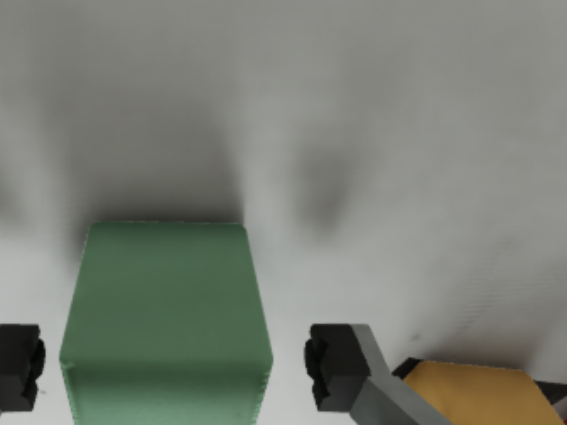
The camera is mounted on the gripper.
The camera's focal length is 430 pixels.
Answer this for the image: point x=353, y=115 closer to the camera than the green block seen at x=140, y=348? no
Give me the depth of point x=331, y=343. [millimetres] 120
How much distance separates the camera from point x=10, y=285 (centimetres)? 12.8
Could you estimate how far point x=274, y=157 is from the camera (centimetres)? 12.0
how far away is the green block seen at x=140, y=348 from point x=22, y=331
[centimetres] 3.9
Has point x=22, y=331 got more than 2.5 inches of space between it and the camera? yes
